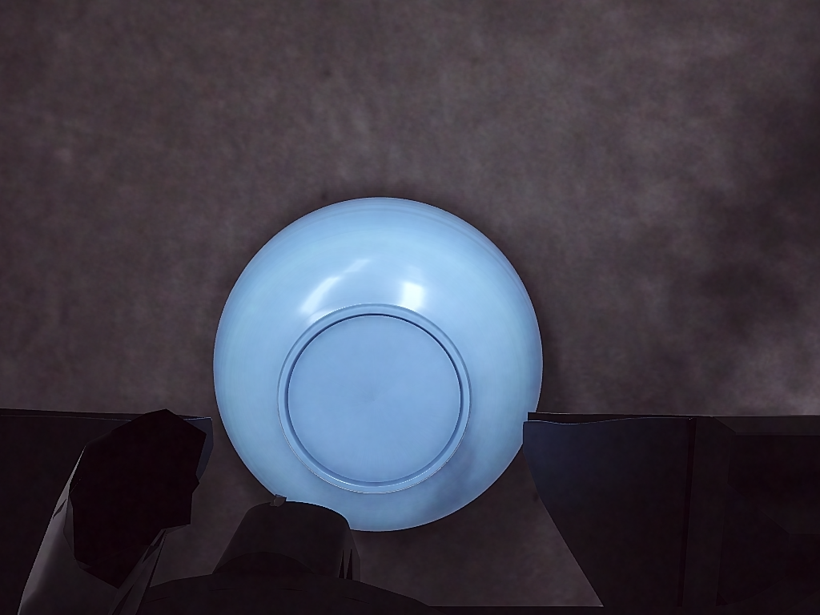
On which side, left or right, of the fingers is the spot at pixel (14, 397)? Answer: Left
fingertips to the blue bowl seen at (415, 323), full move in tool frame pls
[mm] Answer: 13 mm to the right, 23 mm up, 29 mm forward
Measured only along the gripper's pointing direction, how far away from the fingertips is the spot at pixel (146, 192)? [mm] Answer: 87 mm
